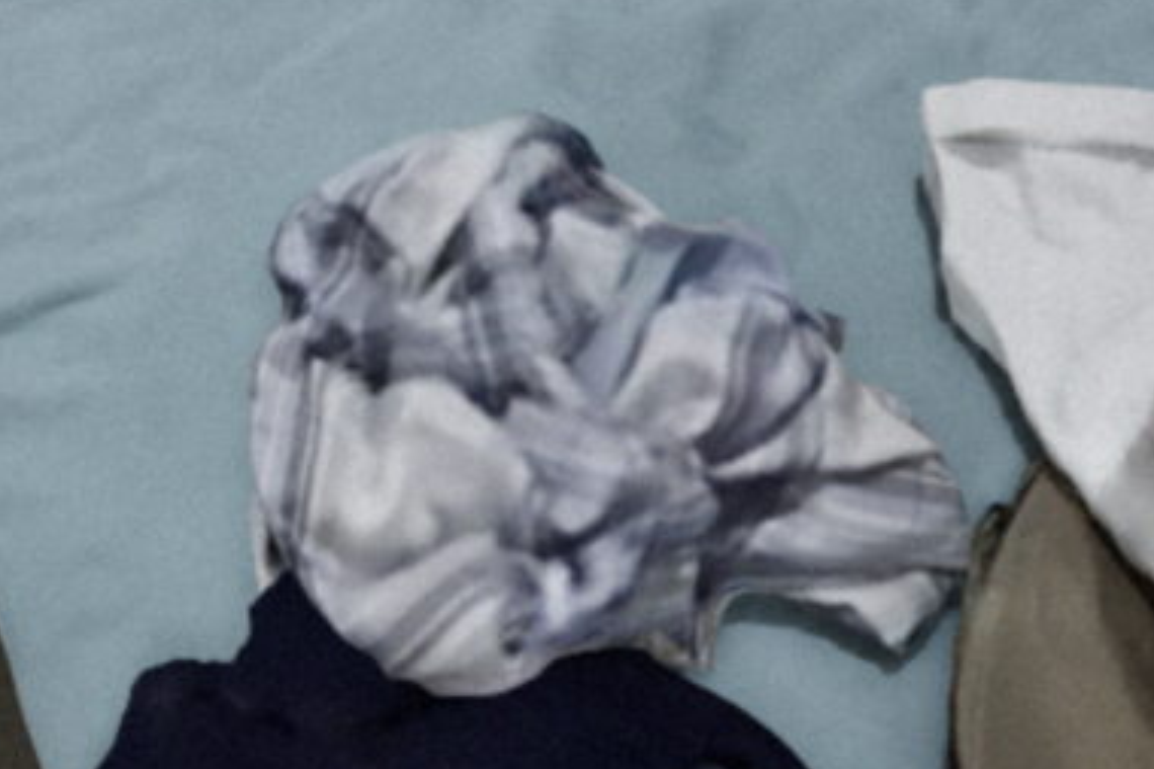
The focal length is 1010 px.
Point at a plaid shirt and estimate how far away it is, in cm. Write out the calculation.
Position in the image: (551, 341)
Edge pixels: (249, 428), (845, 367)
Span in pixels = sqrt((845 - 249)**2 + (428 - 367)**2) = 599 px
Real span ~ 21.7 cm
Depth = focal length * real span / span in pixels = 1010 * 21.7 / 599 = 36.6 cm
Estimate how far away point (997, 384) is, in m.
0.440
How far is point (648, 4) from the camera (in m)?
0.588
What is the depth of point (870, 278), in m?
0.475
